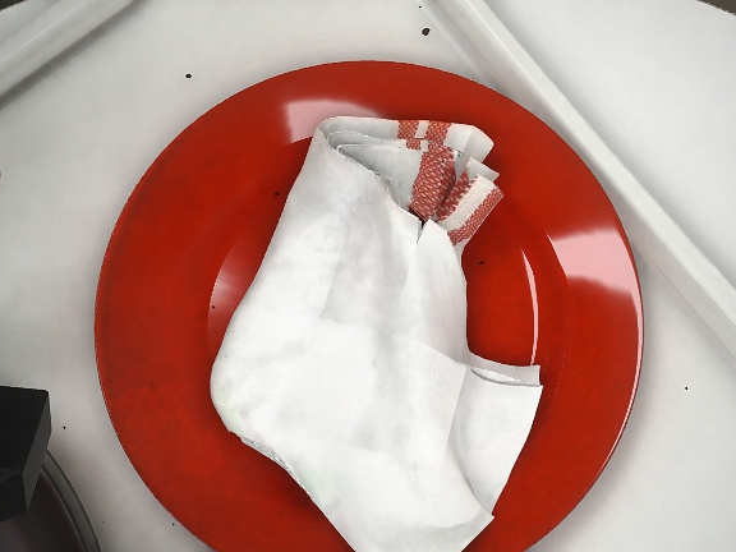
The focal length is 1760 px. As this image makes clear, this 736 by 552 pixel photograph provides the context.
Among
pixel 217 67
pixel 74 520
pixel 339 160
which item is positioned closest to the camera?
pixel 74 520

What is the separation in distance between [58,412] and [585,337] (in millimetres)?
253

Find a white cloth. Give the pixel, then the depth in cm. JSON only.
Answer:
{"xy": [326, 330], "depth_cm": 82.1}

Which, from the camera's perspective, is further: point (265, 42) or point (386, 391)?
point (265, 42)

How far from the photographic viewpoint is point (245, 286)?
85.0 cm

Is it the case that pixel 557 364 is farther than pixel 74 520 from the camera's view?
Yes

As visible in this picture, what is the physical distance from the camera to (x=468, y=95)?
0.855 meters

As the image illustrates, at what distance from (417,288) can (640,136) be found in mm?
159

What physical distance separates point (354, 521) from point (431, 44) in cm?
24.6

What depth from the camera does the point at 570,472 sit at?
0.813m

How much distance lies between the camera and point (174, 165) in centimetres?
84.5

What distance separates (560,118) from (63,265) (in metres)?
0.251

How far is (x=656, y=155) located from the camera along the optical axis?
876 millimetres

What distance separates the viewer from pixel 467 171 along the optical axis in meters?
0.809

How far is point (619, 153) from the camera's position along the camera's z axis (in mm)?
876

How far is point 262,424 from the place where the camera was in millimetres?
819

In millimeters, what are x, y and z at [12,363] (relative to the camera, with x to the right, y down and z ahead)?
(-170, 42, 843)

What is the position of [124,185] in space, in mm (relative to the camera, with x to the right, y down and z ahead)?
(-120, -44, 865)
